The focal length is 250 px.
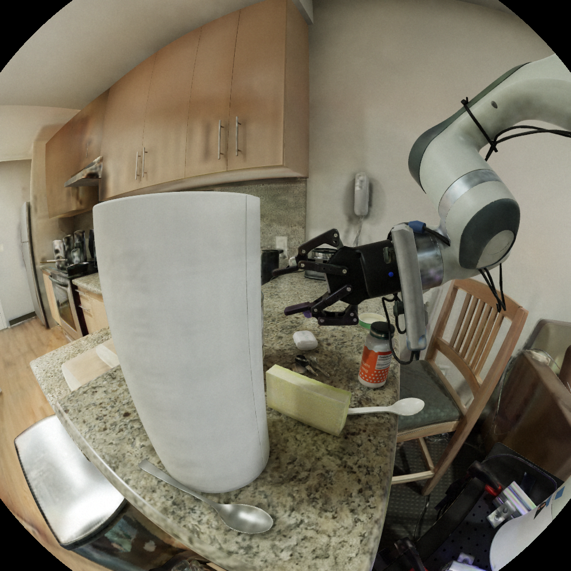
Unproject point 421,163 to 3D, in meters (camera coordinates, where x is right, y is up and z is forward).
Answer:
(0.169, 0.152, 0.245)

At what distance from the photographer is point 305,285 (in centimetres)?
94.0

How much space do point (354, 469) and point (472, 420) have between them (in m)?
0.755

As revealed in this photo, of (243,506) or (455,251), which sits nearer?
(243,506)

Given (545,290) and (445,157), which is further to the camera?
(545,290)

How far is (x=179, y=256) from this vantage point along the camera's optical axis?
0.404ft

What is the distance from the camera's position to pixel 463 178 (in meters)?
0.192

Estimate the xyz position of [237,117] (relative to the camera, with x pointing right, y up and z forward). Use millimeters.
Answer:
(-203, 713, 863)

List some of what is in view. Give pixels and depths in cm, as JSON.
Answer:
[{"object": "telephone handset", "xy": [361, 199], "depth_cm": 103.6}, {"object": "small white case", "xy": [304, 342], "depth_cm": 48.2}, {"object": "wooden chair", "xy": [438, 390], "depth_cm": 75.6}, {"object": "yellow sponge", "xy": [334, 403], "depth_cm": 26.1}, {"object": "keys", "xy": [301, 359], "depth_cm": 42.9}, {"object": "silver spoon", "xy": [232, 512], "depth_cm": 16.5}]

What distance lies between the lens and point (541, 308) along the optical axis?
0.796 meters

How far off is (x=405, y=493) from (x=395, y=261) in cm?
129.8

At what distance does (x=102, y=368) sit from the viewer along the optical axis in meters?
0.486

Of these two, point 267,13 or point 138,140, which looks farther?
point 138,140

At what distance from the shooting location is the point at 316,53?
3.033ft

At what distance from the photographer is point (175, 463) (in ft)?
0.560

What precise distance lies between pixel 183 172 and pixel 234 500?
50.34 inches

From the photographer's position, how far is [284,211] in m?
1.243

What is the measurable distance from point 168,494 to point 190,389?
16.9cm
